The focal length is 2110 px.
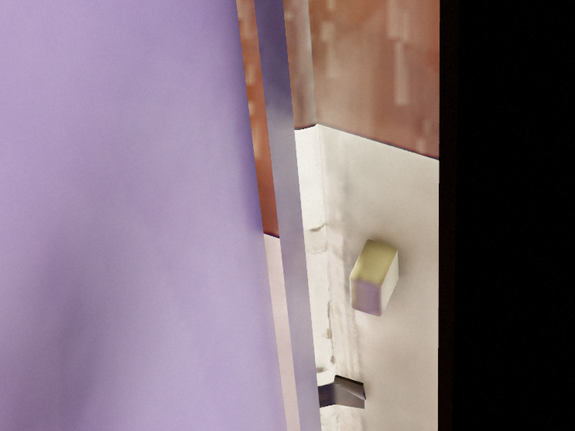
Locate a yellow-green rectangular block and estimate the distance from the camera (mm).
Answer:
(367,292), 750 mm

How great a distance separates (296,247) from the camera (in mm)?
731

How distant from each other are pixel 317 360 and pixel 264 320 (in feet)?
0.400

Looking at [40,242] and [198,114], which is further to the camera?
[198,114]

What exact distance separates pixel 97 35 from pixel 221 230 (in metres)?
0.151

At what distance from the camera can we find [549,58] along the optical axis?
30.98 inches

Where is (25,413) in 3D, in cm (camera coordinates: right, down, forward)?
(-6.6, 5.0, 52.8)

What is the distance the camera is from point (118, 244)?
21.90 inches

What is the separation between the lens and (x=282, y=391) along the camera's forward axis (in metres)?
0.773

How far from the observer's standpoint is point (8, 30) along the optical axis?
45.0cm

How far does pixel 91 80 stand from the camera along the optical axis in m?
0.504

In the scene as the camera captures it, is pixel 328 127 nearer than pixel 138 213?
No

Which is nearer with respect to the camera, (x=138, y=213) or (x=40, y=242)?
(x=40, y=242)

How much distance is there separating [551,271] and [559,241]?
0.048 feet

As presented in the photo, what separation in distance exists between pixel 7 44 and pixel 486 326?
0.415 metres

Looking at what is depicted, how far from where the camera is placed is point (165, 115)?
56.1cm

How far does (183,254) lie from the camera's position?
0.612m

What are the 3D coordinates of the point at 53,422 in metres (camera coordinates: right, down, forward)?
(-0.061, 0.054, 0.549)
